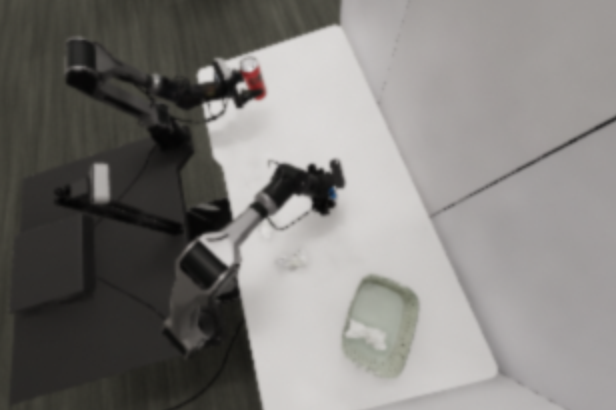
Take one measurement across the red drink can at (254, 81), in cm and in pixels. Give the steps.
Physical span ≈ 14.4 cm
Edges: (246, 56), (260, 99)
Span in pixels = √((260 − 246)² + (99 − 56)²) = 45 px
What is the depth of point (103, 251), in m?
0.963
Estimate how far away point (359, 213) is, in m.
0.902
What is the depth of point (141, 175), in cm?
103.8
